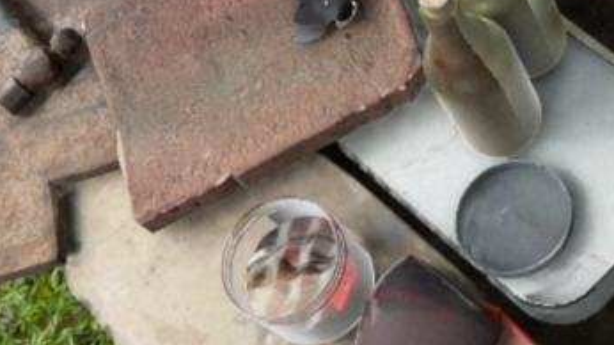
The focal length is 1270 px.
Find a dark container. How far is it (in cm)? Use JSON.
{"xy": [412, 319], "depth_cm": 109.4}
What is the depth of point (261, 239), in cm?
115.6
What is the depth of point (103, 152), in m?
1.289
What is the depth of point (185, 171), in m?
1.220
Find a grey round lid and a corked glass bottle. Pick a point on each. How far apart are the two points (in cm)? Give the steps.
Grey round lid: pixel (517, 244), depth ≈ 114.5 cm
Corked glass bottle: pixel (467, 47), depth ≈ 105.2 cm
Difference across the image ≈ 17.7 cm
Depth difference = 114.5 - 105.2 = 9.3 cm
Total distance = √(difference across the image² + depth difference²) = √(17.7² + 9.3²) = 20.0 cm
